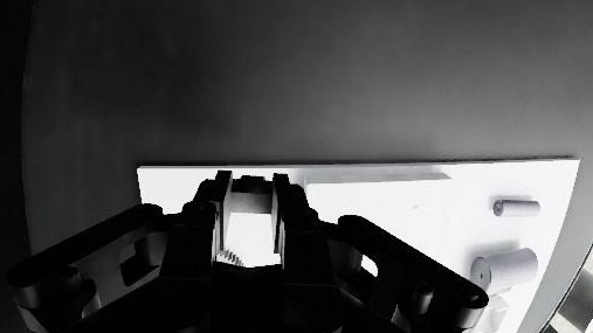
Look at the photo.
end effector tip to the thick grey cylinder at (487, 268) distance (centimeters): 21.0
the thin grey cylinder at (517, 205) L/R of the fingertips: right
Gripper-view vertical move to the thin grey cylinder at (517, 205): down
